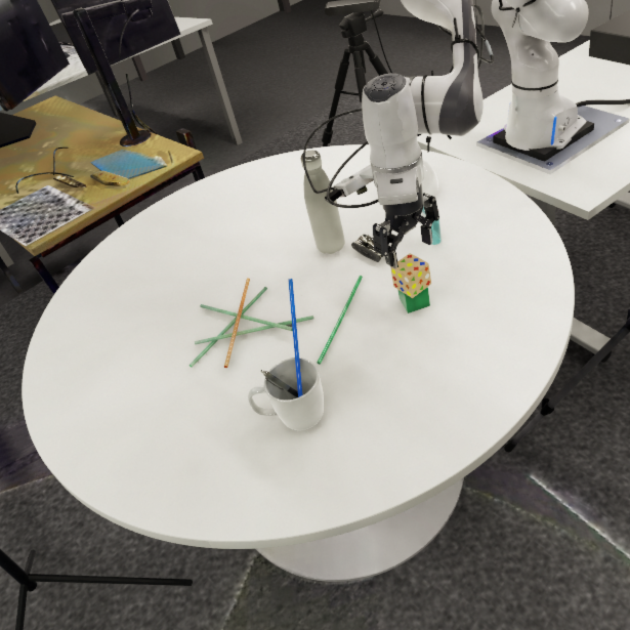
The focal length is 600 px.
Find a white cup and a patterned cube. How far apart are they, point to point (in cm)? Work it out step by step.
White cup: pixel (294, 410), depth ≈ 97.2 cm
Patterned cube: pixel (416, 268), depth ≈ 114.4 cm
Offset across the image ≈ 31.4 cm
Depth offset = 114.4 - 97.2 = 17.2 cm
Total distance = sqrt(offset across the image^2 + depth offset^2) = sqrt(31.4^2 + 17.2^2) = 35.8 cm
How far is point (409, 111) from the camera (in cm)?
94.8
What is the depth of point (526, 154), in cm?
156.8
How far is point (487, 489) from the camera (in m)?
1.658
